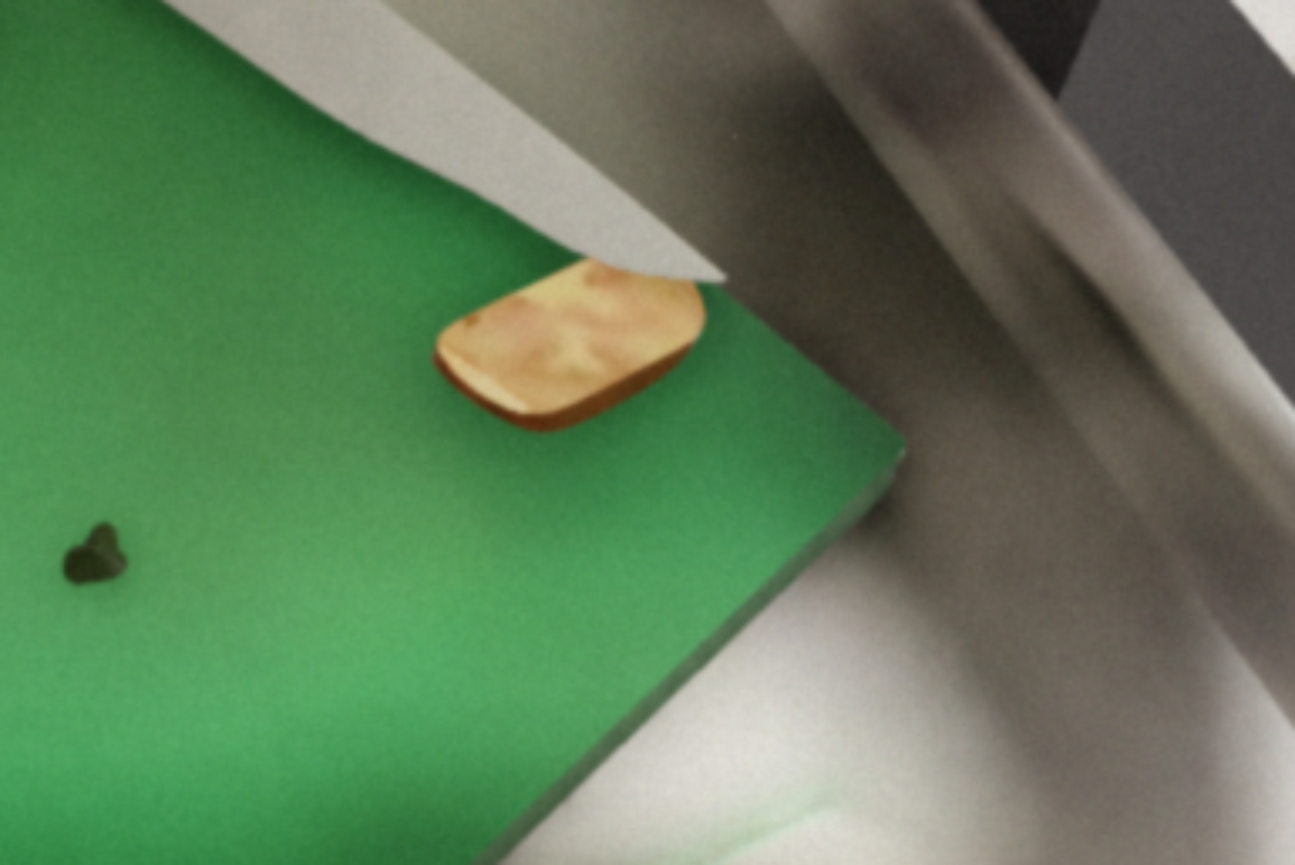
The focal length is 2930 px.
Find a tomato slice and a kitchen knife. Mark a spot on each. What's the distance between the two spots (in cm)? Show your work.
Tomato slice: at (600, 338), depth ≈ 59.6 cm
Kitchen knife: at (250, 5), depth ≈ 64.7 cm
Offset across the image ≈ 10.2 cm
Depth offset = 64.7 - 59.6 = 5.1 cm
Distance = sqrt(offset across the image^2 + depth offset^2) = sqrt(10.2^2 + 5.1^2) = 11.4 cm
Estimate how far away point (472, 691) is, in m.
0.56
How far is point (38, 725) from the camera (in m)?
0.54
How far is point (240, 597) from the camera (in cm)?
56.2
